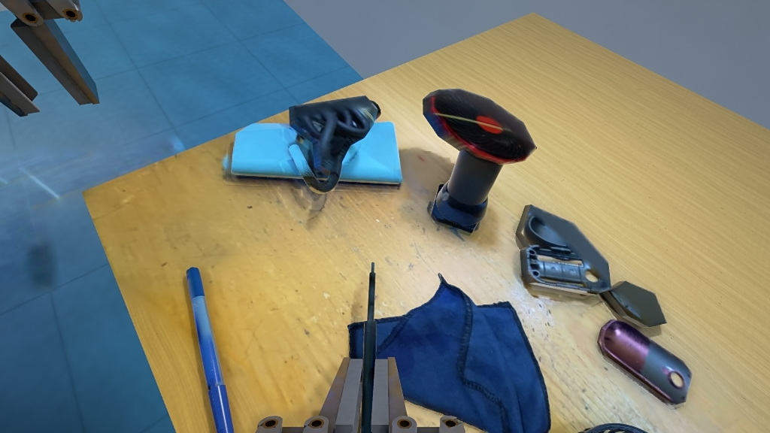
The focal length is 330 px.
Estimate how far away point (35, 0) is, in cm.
17.9
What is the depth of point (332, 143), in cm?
30.2
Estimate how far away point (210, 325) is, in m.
0.241
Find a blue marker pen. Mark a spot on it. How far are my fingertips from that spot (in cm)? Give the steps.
Where the fingertips would meet: at (368, 376), depth ≈ 19.8 cm
Blue marker pen: at (210, 369), depth ≈ 22.2 cm
Forward = object depth - fingertip depth = 22.2 - 19.8 = 2.4 cm
Right of the fingertips ≈ -10.8 cm
Down from the fingertips ≈ 0.7 cm
Distance = sqrt(forward^2 + right^2 + down^2) = sqrt(2.4^2 + (-10.8)^2 + 0.7^2) = 11.1 cm
